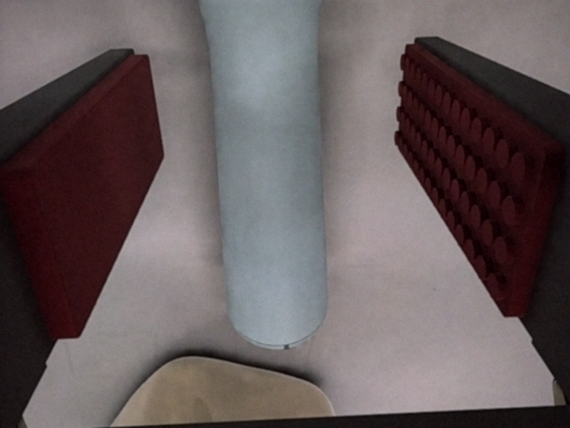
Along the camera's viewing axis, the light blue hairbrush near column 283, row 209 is 4.3 inches out.
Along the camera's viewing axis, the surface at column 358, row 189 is 5.9 inches out.
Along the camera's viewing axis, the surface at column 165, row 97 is 4.8 inches out.
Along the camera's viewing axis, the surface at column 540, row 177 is 1.9 inches out.
